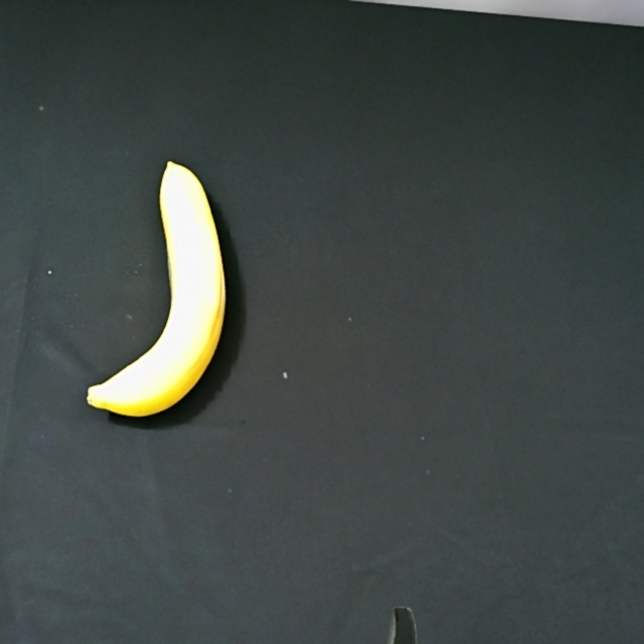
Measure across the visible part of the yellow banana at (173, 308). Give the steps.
Real size ≈ 14.8 cm
Edge pixels: (136, 415), (209, 206)
Size in the image = √((209 - 136)² + (415 - 206)²) = 221 px
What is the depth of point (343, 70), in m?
0.82
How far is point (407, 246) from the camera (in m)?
0.76
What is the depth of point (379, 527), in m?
0.67
